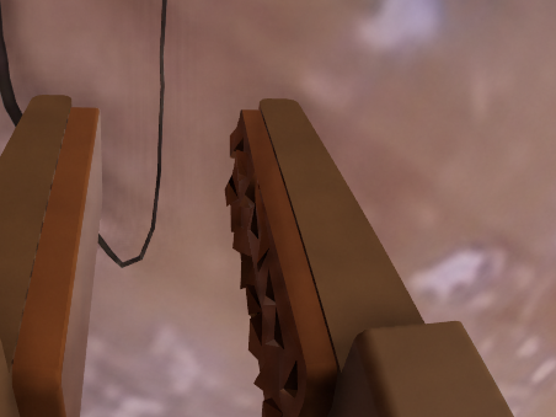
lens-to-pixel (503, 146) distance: 4.1 in
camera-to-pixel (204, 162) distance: 3.7 in
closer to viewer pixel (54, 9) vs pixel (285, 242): Pixel (285, 242)
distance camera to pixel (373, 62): 3.5 in
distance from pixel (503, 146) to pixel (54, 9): 3.1 in
